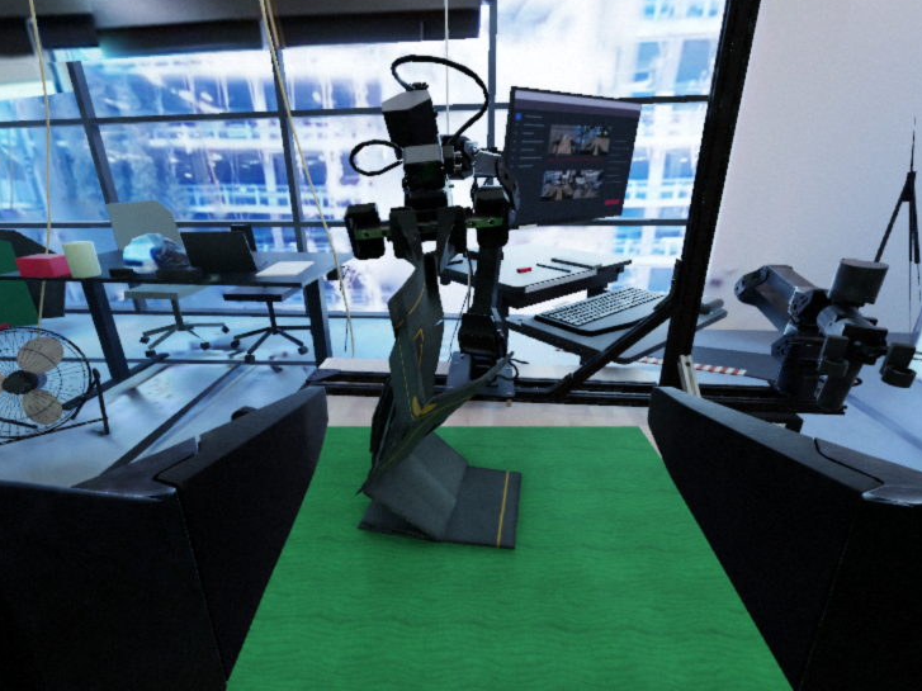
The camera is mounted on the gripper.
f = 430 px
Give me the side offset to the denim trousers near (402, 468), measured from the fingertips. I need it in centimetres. left 5.8 cm
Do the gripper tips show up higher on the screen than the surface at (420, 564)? yes
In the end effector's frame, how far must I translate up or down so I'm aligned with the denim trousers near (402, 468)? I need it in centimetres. down 23.4 cm
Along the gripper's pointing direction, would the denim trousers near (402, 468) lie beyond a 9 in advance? yes
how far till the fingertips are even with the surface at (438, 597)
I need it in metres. 0.187 m
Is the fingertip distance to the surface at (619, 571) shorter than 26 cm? no
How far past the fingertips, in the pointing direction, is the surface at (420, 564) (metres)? 0.220 m
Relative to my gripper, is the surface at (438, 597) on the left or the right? left
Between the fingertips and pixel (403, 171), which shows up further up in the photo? pixel (403, 171)
